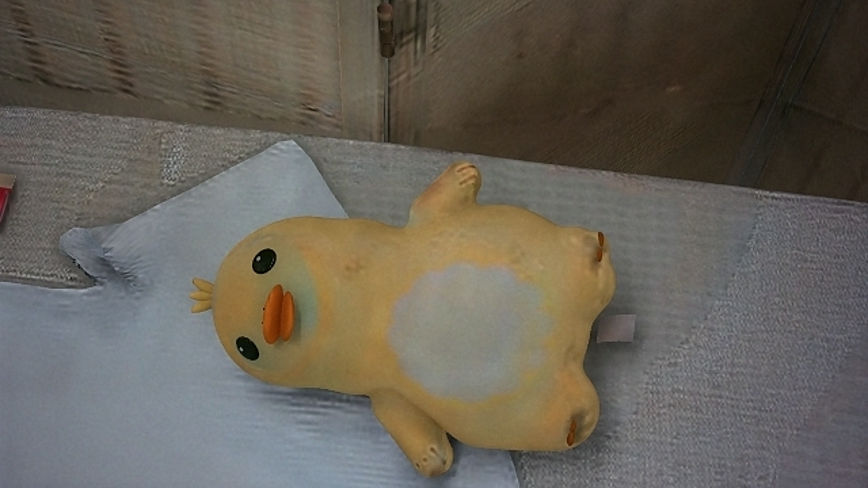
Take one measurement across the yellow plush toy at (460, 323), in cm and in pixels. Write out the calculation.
Actual size ≈ 18.7 cm
Edges: (281, 219), (599, 404)
Size in the image = sqrt((599 - 281)^2 + (404 - 219)^2) = 368 px
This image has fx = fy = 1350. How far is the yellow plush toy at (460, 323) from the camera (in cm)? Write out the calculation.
Distance = focal length * actual size / size in the image = 1350 * 18.7 / 368 = 68.6 cm
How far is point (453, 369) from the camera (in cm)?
66.3
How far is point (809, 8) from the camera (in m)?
1.23
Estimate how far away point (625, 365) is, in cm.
75.6
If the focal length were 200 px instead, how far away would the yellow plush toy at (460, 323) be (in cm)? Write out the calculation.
Distance = focal length * actual size / size in the image = 200 * 18.7 / 368 = 10.2 cm
